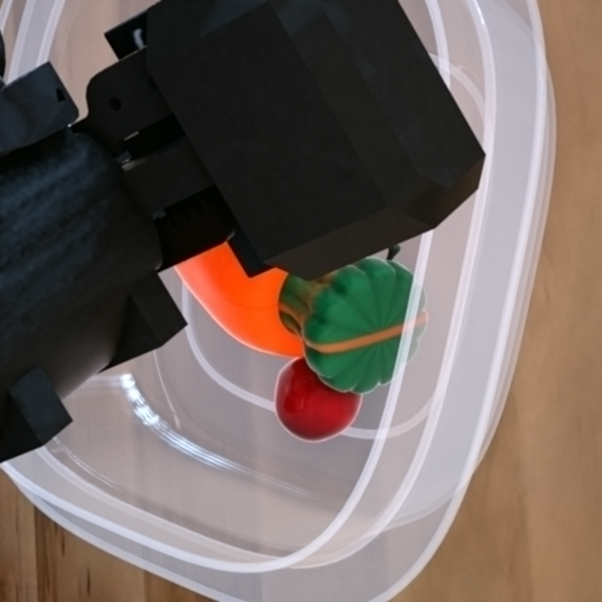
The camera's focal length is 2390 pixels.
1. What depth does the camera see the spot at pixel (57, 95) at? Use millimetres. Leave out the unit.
471
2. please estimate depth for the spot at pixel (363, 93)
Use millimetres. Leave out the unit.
434
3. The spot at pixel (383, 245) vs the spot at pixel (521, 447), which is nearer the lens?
spot at pixel (383, 245)
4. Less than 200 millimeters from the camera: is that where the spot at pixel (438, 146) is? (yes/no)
no
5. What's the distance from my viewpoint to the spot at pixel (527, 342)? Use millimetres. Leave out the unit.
571
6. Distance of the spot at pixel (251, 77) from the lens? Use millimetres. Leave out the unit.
439
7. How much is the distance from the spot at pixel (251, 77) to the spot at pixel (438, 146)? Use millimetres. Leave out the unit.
37
